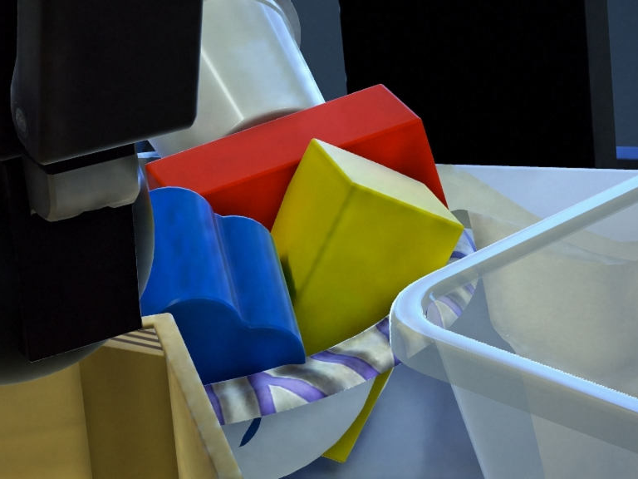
Input: quick q: the spot at pixel x=250, y=422 farther from cam than the spot at pixel x=188, y=68?
a. Yes b. No
Output: a
Input: Looking at this photo, is the spot at pixel x=483, y=5 farther from the camera than the spot at pixel x=59, y=363?
a. Yes b. No
Output: a
Input: Estimate depth: the spot at pixel x=536, y=172.
a. 50.4 centimetres b. 90.6 centimetres
Output: b
Input: Let me check the distance from the spot at pixel x=327, y=313 to the spot at pixel x=536, y=172.
a. 32.0 centimetres b. 101.7 centimetres c. 17.9 centimetres d. 57.0 centimetres
Output: c
Input: What is the distance between the camera and the spot at pixel x=327, y=313?
a. 73.9 centimetres b. 43.8 centimetres
Output: a
Input: camera to the spot at pixel x=199, y=435 distance pls
a. 24.2 centimetres b. 63.9 centimetres c. 14.9 centimetres d. 39.3 centimetres
Output: b
